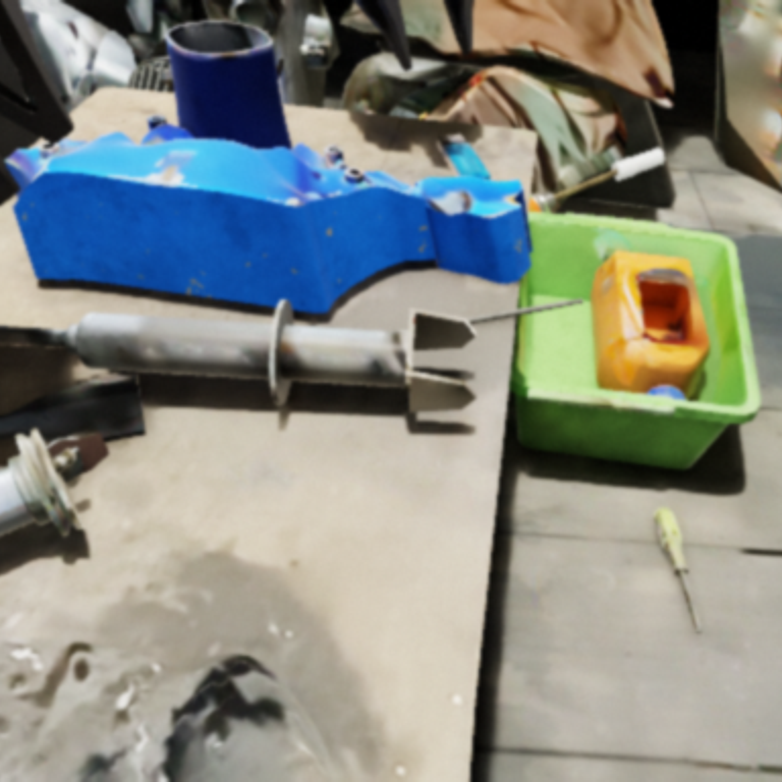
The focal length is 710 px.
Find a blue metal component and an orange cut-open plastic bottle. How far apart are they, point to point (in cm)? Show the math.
Blue metal component: pixel (88, 214), depth ≈ 42.5 cm
Orange cut-open plastic bottle: pixel (626, 300), depth ≈ 70.6 cm
Gap in the image plane ≈ 38.7 cm
Depth gap = 70.6 - 42.5 = 28.1 cm
Total distance = √(gap in the image plane² + depth gap²) = √(38.7² + 28.1²) = 47.8 cm
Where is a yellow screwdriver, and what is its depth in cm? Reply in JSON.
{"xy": [668, 540], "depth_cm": 58.6}
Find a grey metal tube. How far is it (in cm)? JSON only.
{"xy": [353, 363], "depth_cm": 37.2}
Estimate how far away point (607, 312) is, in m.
0.716
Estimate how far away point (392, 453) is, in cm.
37.5
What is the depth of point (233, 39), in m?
0.498
